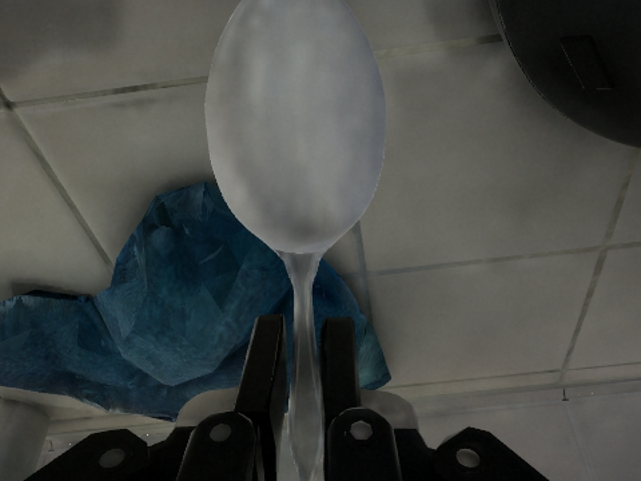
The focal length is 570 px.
Checking the spot at pixel (170, 341) against the white plastic spoon at (281, 134), the one with less depth is the white plastic spoon at (281, 134).
Between the spot at pixel (446, 398) and the spot at pixel (234, 394), the nearer to the camera turns out to be the spot at pixel (234, 394).
From the viewpoint of this photo, the spot at pixel (536, 60) is 6.5 inches away.
The vector from the spot at pixel (536, 60) to the white plastic spoon at (281, 134) has a length of 4.1 inches.
